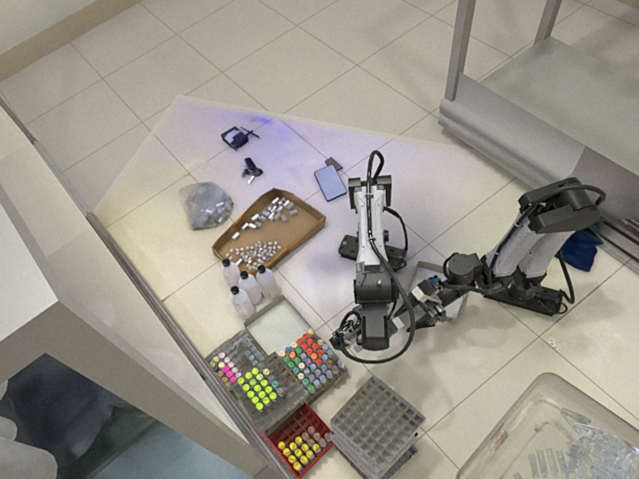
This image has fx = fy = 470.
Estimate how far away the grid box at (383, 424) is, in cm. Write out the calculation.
Physical span ≈ 14.9 cm
Edges: (351, 396), (405, 444)
Span in pixels = √((405 - 351)² + (444 - 396)²) = 72 px
Depth = focal length × physical span / span in pixels = 470 × 14.9 / 72 = 97.3 cm
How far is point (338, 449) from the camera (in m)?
1.180
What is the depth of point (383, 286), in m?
0.915
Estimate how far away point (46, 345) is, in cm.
30.6
